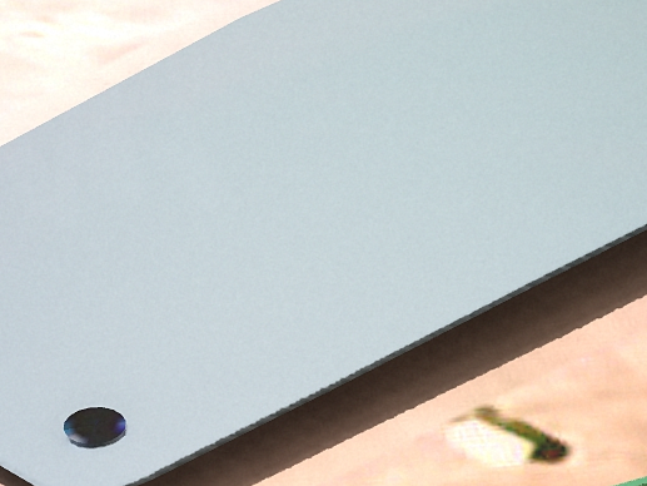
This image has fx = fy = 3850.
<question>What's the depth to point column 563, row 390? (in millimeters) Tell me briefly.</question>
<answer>Somewhere near 568 millimeters.</answer>
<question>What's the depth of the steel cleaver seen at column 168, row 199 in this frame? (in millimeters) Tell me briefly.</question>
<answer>Looks like 604 millimeters.</answer>
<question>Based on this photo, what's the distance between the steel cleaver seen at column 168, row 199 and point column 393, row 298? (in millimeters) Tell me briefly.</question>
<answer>My estimate is 49 millimeters.</answer>
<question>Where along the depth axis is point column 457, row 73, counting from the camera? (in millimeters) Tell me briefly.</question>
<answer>The depth is 630 millimeters.</answer>
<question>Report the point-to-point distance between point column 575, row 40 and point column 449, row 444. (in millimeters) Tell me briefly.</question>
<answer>My estimate is 104 millimeters.</answer>
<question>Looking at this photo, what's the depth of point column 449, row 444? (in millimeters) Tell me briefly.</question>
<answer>The camera is 558 millimeters from point column 449, row 444.</answer>
